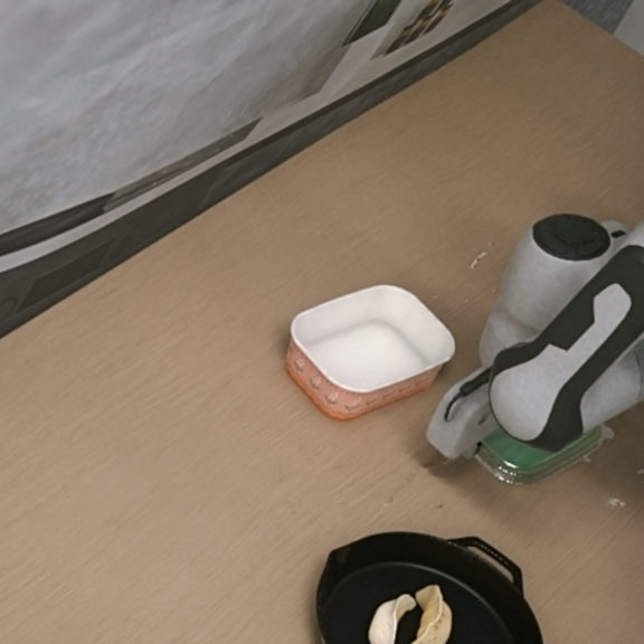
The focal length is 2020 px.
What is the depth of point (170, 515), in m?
1.86
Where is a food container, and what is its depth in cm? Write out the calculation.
Pixel: (370, 337)
Opposite edges: (292, 380), (439, 320)
Size in the image = sqrt((439 - 292)**2 + (380 - 320)**2) = 159 px
Real size ~ 17.1 cm
Distance = focal length * real size / size in the image = 2020 * 17.1 / 159 = 217.2 cm
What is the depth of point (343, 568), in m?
1.85
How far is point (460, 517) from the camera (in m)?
1.96
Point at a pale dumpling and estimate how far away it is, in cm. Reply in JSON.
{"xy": [381, 627], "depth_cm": 179.5}
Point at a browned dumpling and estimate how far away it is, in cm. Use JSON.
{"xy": [439, 632], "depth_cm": 181.4}
